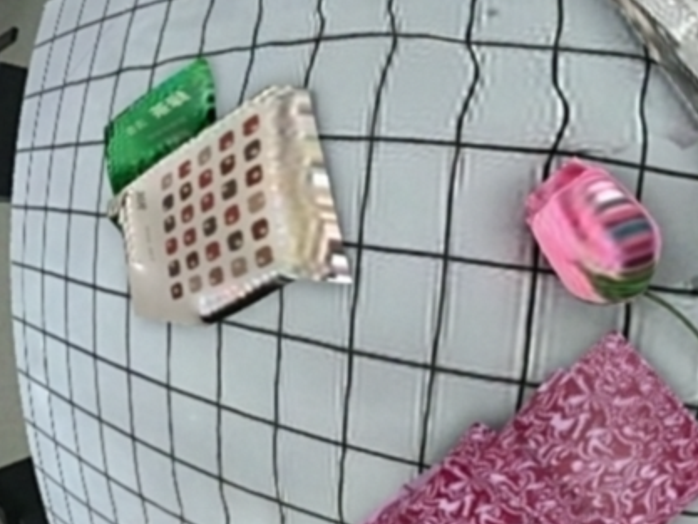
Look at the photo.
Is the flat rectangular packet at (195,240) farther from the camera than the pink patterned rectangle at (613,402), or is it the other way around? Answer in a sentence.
Between the pink patterned rectangle at (613,402) and the flat rectangular packet at (195,240), the one that lies farther from the camera is the flat rectangular packet.
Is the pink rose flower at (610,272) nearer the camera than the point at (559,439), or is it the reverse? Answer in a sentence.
Of the pink rose flower at (610,272) and the point at (559,439), nearest the camera position is the pink rose flower at (610,272).
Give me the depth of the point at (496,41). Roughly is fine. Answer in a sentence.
The point at (496,41) appears at a camera distance of 0.18 m.
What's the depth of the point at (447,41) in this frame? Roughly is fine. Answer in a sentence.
The distance from the camera to the point at (447,41) comes out to 0.19 m.
